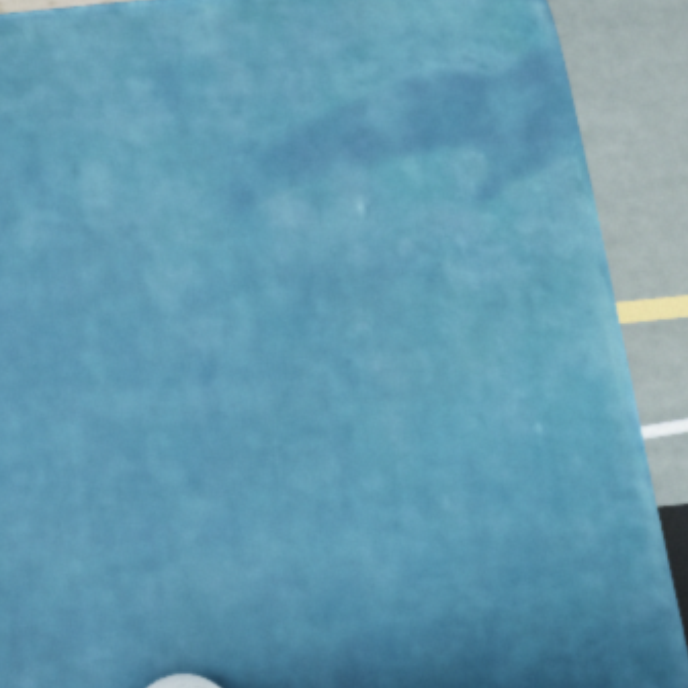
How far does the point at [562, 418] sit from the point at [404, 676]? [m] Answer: It's about 0.188 m.
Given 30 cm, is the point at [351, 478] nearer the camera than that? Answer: No.
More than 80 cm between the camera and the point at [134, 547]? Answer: No.
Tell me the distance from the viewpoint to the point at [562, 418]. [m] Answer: It's roughly 0.423 m from the lens.
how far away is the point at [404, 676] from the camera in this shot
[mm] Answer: Around 340 mm.
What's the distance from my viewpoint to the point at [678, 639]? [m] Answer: Approximately 0.393 m.
